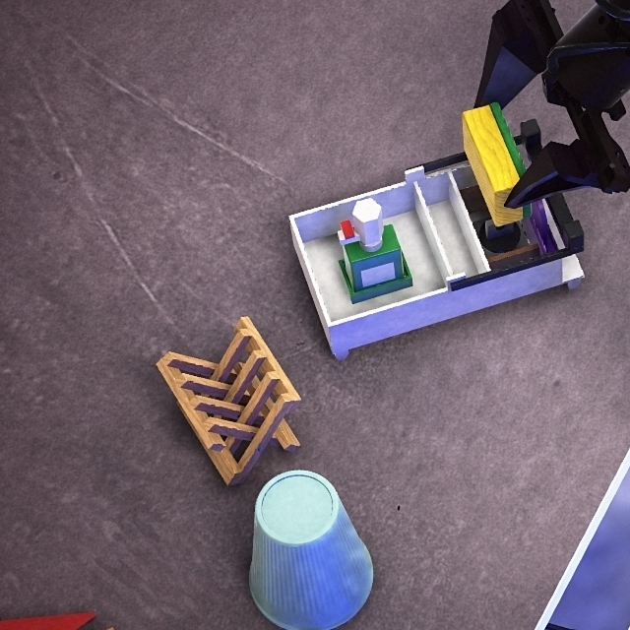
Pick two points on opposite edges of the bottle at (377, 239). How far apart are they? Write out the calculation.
True size ~ 3.9 cm
Edge pixels: (343, 250), (396, 234)
Size in the image = sqrt((396 - 343)**2 + (250 - 234)**2) = 55 px
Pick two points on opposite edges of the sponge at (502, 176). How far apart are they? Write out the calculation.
True size ~ 8.4 cm
Edge pixels: (474, 108), (520, 220)
Size in the image = sqrt((520 - 474)**2 + (220 - 108)**2) = 121 px
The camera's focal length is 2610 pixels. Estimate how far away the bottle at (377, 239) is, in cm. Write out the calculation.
Depth = focal length * true size / size in the image = 2610 * 3.9 / 55 = 185.1 cm
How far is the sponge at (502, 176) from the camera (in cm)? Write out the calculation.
Depth = focal length * true size / size in the image = 2610 * 8.4 / 121 = 181.2 cm
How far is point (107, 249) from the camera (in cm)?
192.7
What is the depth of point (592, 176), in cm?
173.1
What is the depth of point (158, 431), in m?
1.85
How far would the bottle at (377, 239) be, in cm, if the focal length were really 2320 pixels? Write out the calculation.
Depth = focal length * true size / size in the image = 2320 * 3.9 / 55 = 164.5 cm
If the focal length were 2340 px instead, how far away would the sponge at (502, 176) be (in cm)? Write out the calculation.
Depth = focal length * true size / size in the image = 2340 * 8.4 / 121 = 162.4 cm
